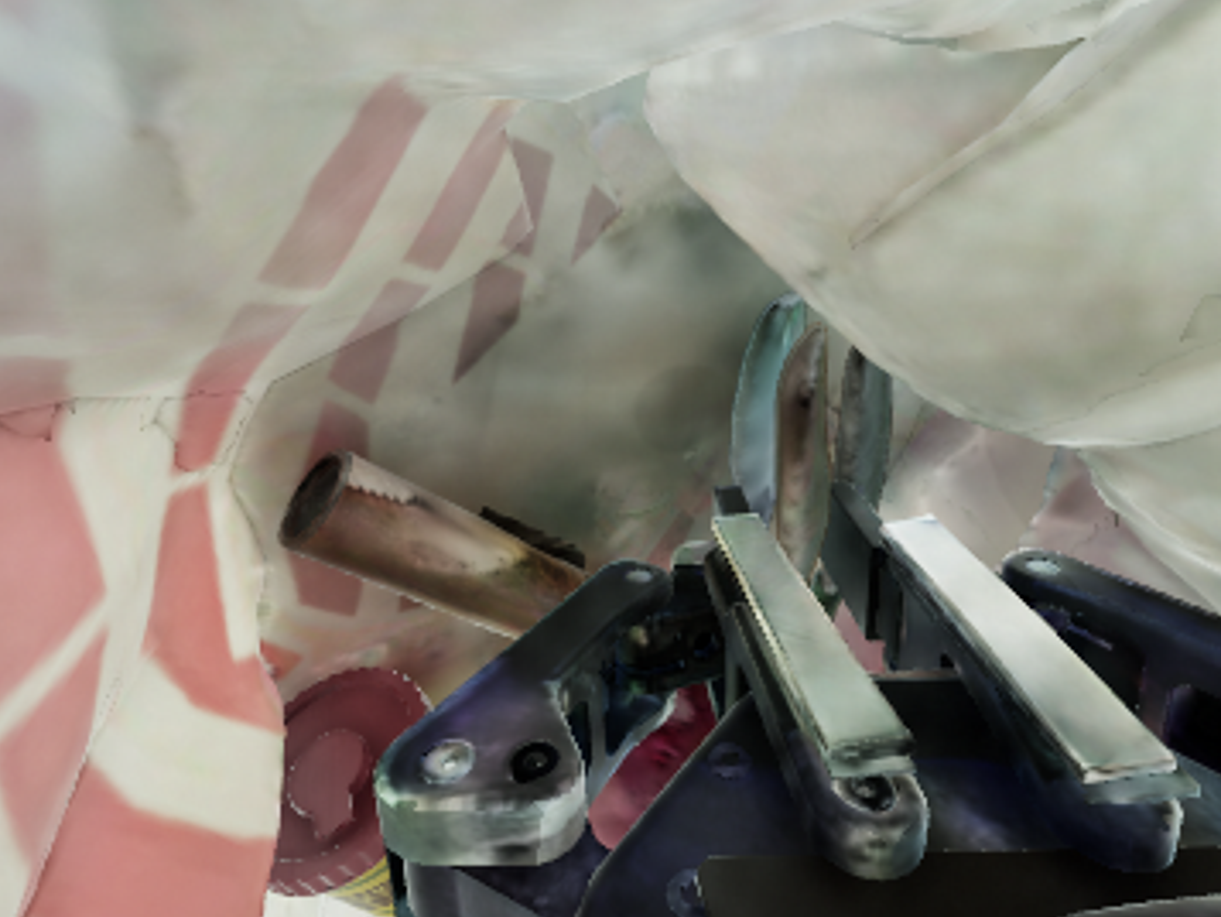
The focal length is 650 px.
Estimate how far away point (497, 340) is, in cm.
16.6
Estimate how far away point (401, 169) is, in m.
0.084
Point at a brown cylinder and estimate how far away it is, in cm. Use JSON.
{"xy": [422, 542], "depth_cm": 15.1}
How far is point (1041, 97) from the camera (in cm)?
6.4
